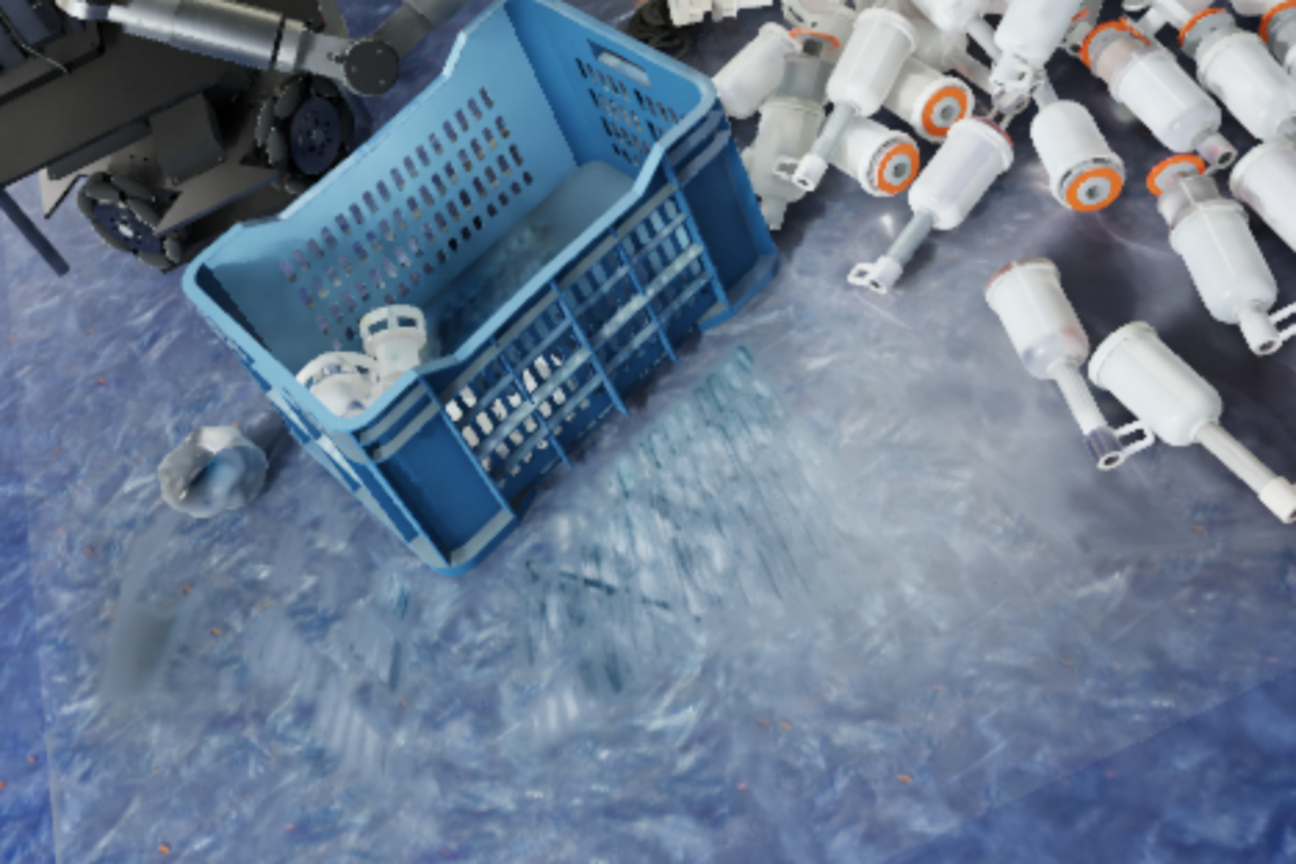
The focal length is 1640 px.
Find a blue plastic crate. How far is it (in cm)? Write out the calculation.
Pixel: (574, 256)
Edges: (302, 445), (691, 67)
Apparent size = sqrt((691 - 302)^2 + (445 - 67)^2) = 542 px
Physical size ≈ 62.4 cm
Depth = focal length * physical size / apparent size = 1640 * 62.4 / 542 = 188.8 cm
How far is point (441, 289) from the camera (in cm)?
218.1
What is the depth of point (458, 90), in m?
2.058
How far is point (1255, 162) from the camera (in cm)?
178.9
